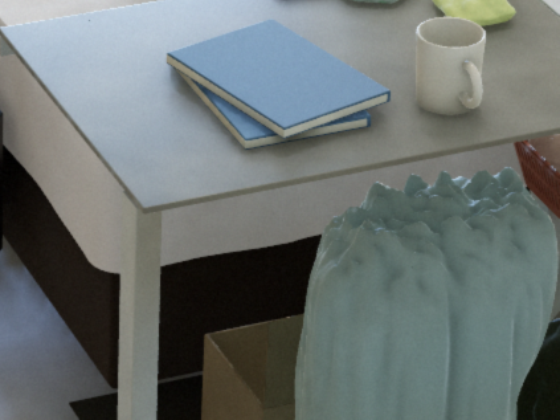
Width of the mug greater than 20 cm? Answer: Nope
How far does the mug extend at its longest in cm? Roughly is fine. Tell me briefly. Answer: Around 11 cm long.
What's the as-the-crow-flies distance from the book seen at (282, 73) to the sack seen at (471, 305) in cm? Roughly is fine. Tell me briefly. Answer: I'd say 34 cm.
